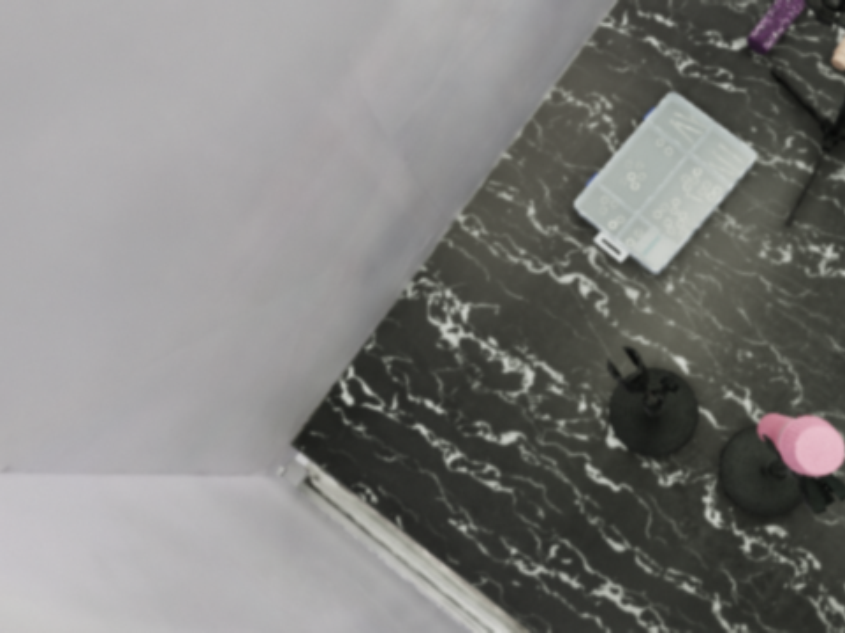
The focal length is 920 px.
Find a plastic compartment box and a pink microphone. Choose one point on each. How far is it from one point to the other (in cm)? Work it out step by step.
Plastic compartment box: pixel (657, 206), depth ≈ 118.5 cm
Pink microphone: pixel (822, 443), depth ≈ 68.5 cm
Gap across the image ≈ 24.3 cm
Depth gap = 118.5 − 68.5 = 50.0 cm
Distance = √(gap across the image² + depth gap²) = √(24.3² + 50.0²) = 55.6 cm
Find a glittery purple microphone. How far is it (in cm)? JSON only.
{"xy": [777, 13], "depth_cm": 119.9}
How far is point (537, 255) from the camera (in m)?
1.225
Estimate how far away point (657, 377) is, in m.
1.163
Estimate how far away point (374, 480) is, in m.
1.204
